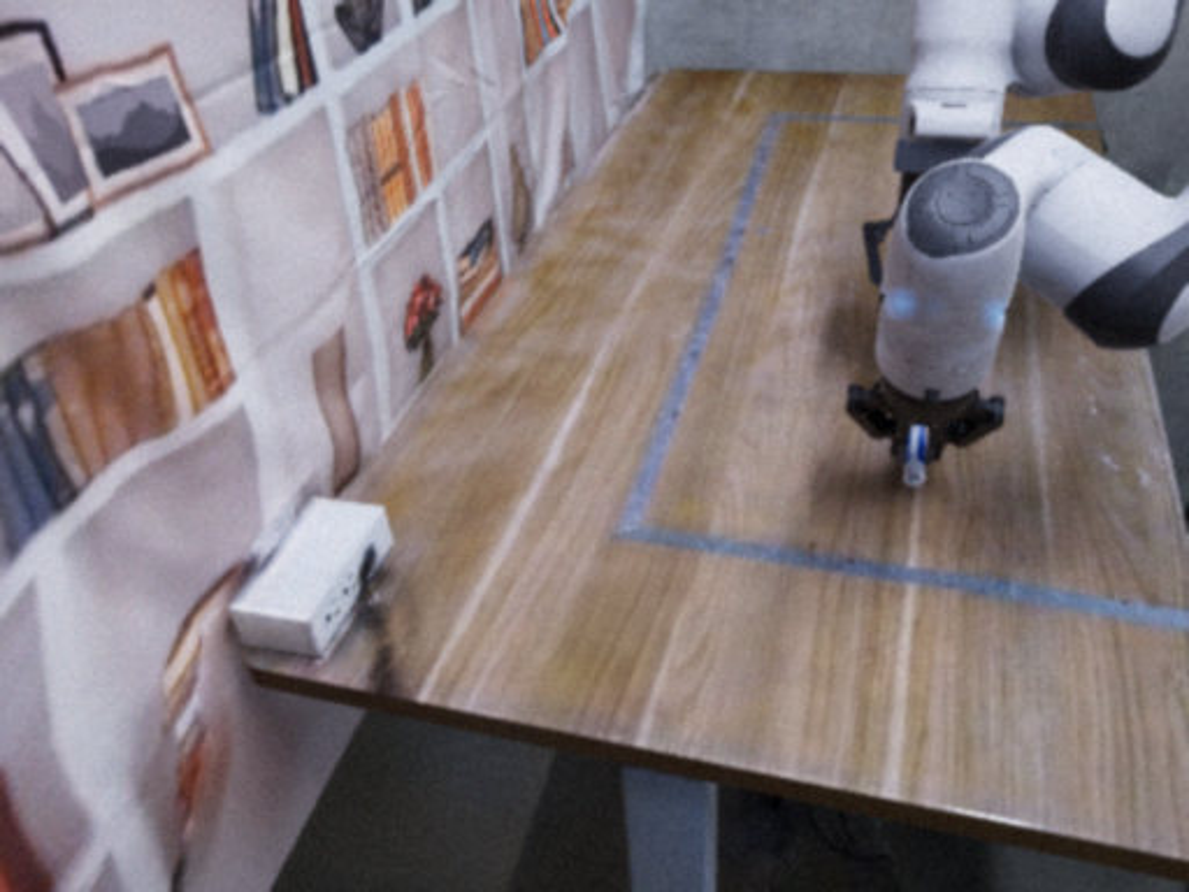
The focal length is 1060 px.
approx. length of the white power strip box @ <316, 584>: 14.4 centimetres.
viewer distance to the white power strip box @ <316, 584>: 84.1 centimetres.
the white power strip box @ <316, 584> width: 8.4 centimetres.
